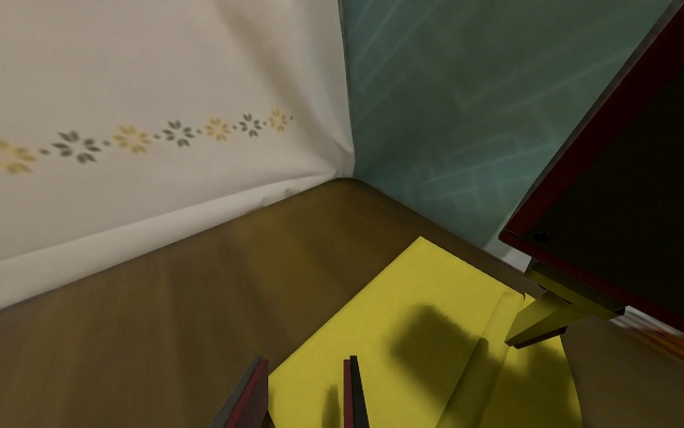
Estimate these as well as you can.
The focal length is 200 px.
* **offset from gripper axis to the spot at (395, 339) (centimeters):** right: 6, down: 2
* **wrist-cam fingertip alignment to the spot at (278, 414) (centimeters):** left: 2, down: 5
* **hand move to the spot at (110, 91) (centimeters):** left: 21, up: 20, forward: 10
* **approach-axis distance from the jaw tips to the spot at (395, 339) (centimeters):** 7
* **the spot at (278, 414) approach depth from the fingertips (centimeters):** 3
